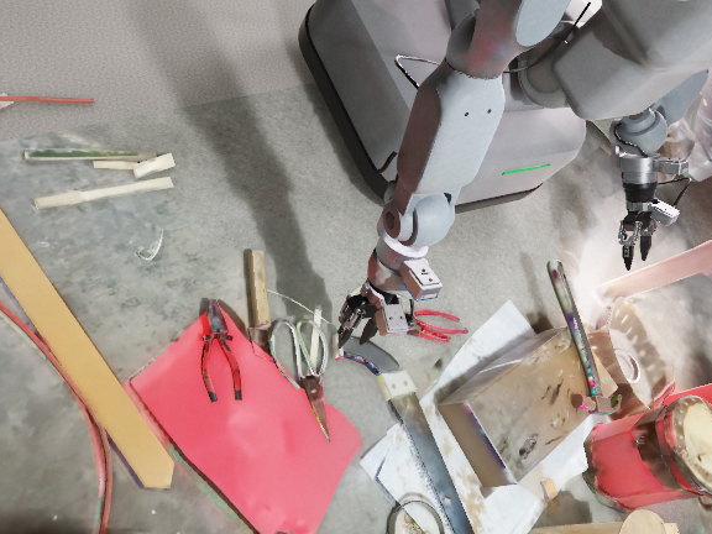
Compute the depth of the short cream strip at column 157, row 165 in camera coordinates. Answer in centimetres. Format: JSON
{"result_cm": 113.9}
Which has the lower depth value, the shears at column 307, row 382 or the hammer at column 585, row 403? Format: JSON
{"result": "shears"}
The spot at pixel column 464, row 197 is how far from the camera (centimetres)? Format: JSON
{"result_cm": 133.2}
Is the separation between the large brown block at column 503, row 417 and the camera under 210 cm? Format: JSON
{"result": true}
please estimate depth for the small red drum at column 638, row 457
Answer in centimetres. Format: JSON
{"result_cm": 123.9}
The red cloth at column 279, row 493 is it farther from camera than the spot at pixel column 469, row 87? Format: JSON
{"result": true}
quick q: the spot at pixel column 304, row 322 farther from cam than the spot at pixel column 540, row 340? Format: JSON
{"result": false}
